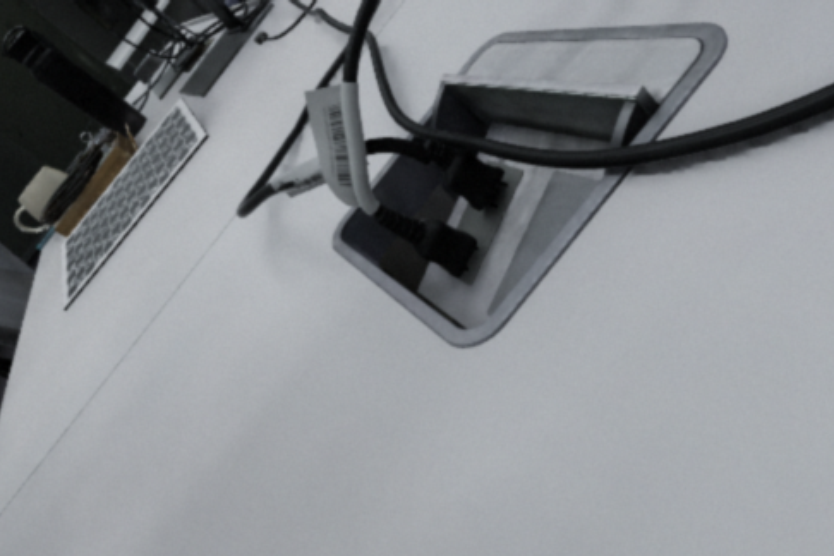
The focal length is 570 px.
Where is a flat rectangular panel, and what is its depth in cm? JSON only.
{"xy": [112, 223], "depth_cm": 79.7}
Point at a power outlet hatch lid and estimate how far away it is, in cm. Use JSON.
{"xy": [529, 88], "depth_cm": 26.0}
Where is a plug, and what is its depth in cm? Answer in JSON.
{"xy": [457, 249], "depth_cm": 31.4}
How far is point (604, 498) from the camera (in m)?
0.154
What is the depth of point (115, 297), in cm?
62.2
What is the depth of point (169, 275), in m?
0.531
